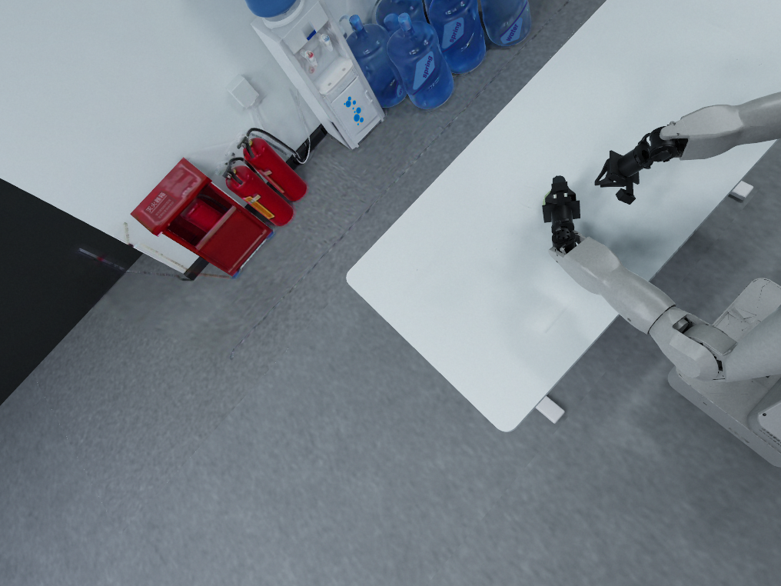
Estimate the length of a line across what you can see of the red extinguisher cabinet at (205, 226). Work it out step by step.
True span ≈ 59.1 cm
Opposite edges: (156, 186), (246, 259)
Apparent span = √((246 − 156)² + (259 − 186)²) = 116 px
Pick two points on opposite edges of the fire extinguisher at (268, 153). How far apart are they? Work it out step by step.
True span ≈ 47.6 cm
Opposite edges: (246, 133), (306, 188)
Apparent span = √((306 − 246)² + (188 − 133)²) = 81 px
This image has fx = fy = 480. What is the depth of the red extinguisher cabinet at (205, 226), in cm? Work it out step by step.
Distance from the camera = focal length × true span / apparent span = 480 × 59.1 / 116 = 244.6 cm
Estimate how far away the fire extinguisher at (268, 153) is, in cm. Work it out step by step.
Distance from the camera = focal length × true span / apparent span = 480 × 47.6 / 81 = 282.1 cm
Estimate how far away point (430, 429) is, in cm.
219.4
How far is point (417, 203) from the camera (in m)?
1.645
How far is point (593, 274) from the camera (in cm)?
118.4
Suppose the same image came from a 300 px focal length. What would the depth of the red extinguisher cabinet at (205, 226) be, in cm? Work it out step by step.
Distance from the camera = focal length × true span / apparent span = 300 × 59.1 / 116 = 152.8 cm
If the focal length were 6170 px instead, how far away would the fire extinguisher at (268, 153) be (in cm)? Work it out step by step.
Distance from the camera = focal length × true span / apparent span = 6170 × 47.6 / 81 = 3625.8 cm
